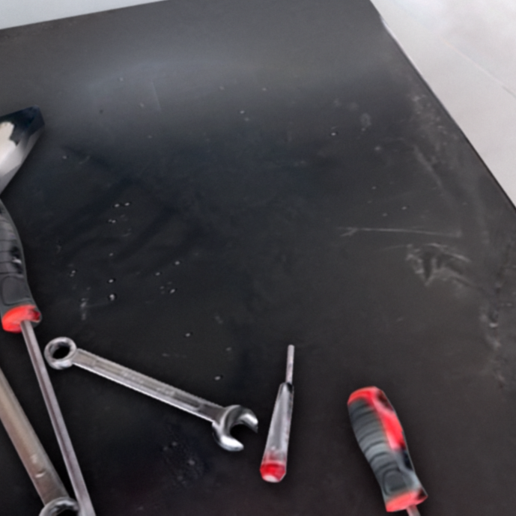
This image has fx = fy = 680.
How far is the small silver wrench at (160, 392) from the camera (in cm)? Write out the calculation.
Physical span: about 12.9 cm
Opposite edges: (51, 340), (232, 426)
Span in pixels = sqrt((232 - 51)^2 + (426 - 340)^2) = 200 px
Depth = focal length * physical span / span in pixels = 680 * 12.9 / 200 = 43.9 cm
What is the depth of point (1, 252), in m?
0.45
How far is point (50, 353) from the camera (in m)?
0.43
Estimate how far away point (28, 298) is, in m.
0.44
